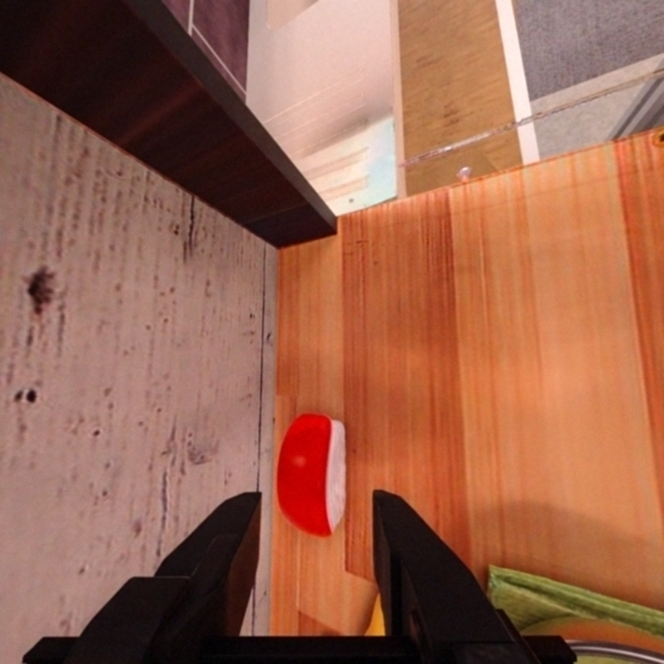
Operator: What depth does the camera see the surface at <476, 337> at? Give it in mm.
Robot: 112 mm.
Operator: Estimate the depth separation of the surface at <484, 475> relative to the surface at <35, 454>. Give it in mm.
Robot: 39 mm.
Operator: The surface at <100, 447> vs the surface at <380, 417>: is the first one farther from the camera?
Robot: No.
